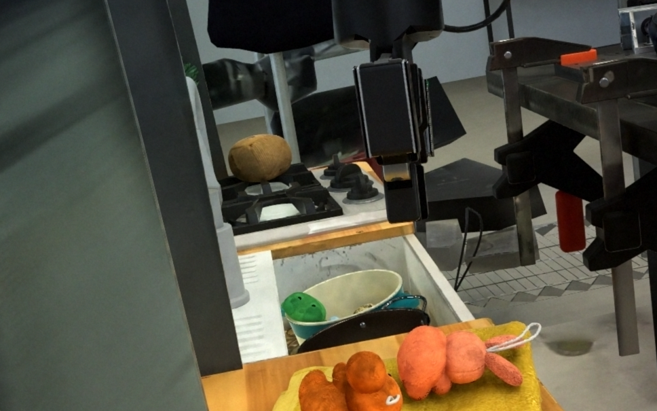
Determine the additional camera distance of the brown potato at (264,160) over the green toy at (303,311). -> 12.5 in
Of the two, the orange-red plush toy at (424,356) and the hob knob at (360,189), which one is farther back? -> the hob knob
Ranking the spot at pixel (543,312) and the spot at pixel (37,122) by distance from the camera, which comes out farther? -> the spot at pixel (543,312)
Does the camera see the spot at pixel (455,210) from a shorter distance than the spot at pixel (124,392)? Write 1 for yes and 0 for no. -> 0
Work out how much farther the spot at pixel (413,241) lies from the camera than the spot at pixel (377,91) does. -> 19.3 in
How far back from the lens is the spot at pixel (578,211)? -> 41.2 in
